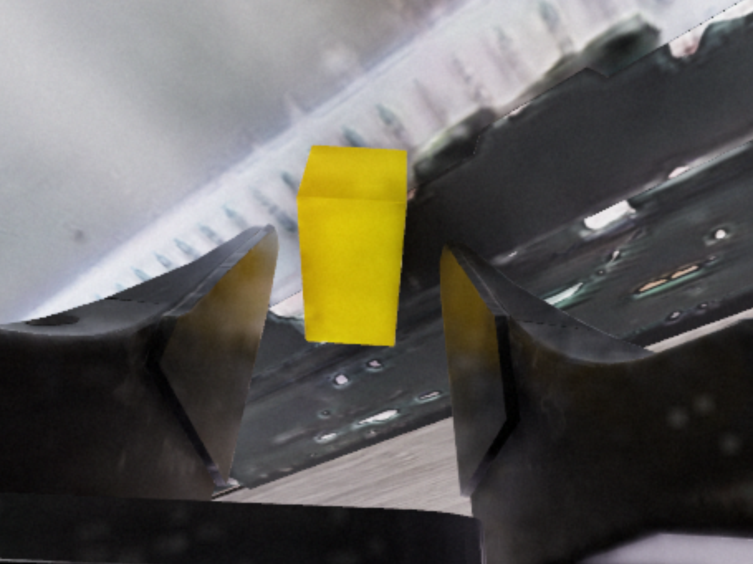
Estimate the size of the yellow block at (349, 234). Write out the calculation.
True span ~ 5.4 cm
Edge pixels: (343, 341), (354, 147)
Span in the image = sqrt((354 - 343)**2 + (341 - 147)**2) = 194 px
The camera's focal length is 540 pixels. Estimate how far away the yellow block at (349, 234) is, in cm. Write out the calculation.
Distance = focal length * true span / span in the image = 540 * 5.4 / 194 = 15.0 cm
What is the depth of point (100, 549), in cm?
2.6
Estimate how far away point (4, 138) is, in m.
0.145
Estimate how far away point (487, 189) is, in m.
0.146
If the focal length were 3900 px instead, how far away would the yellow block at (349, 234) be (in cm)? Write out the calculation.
Distance = focal length * true span / span in the image = 3900 * 5.4 / 194 = 108.6 cm
